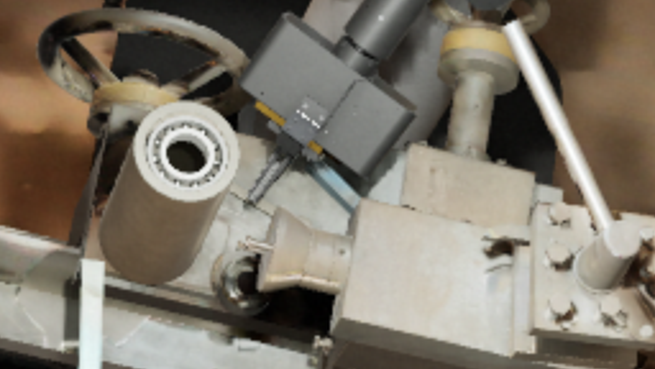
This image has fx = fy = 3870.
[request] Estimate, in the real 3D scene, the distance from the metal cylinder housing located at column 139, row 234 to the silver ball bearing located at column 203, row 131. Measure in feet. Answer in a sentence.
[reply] My estimate is 0.4 ft.
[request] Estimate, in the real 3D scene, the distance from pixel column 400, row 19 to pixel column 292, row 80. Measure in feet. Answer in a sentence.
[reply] My estimate is 0.4 ft.
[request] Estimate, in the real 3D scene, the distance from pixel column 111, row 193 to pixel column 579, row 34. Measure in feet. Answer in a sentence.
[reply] My estimate is 3.9 ft.
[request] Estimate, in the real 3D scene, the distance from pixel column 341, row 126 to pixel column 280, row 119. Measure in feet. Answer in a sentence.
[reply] My estimate is 0.2 ft.
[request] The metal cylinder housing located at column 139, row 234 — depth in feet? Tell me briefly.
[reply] Depth: 10.9 ft.
